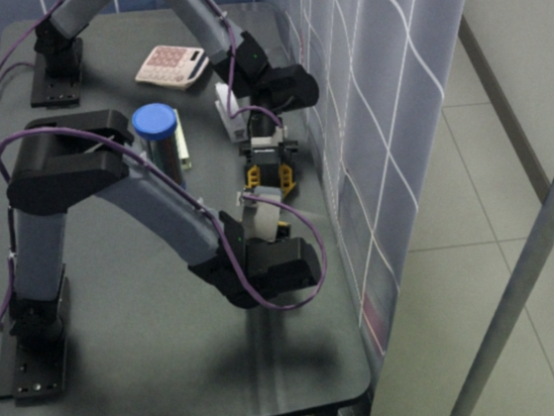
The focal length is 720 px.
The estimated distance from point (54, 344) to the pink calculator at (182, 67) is 66 cm.
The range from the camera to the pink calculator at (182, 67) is 147 cm.
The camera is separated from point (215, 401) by 102 cm.
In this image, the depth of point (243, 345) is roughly 108 cm.
